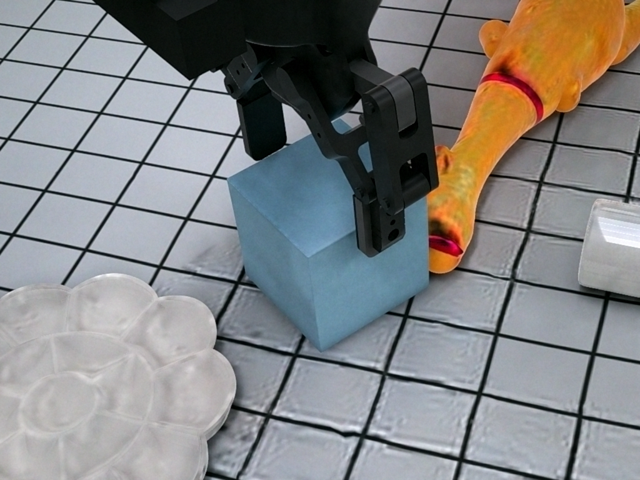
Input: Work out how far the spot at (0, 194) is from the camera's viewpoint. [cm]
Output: Close to 65.3cm.
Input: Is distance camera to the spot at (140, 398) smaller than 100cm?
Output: Yep
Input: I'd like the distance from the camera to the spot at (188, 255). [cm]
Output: Approximately 60.2cm.
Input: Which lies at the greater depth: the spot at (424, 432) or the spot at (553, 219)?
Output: My answer is the spot at (553, 219).
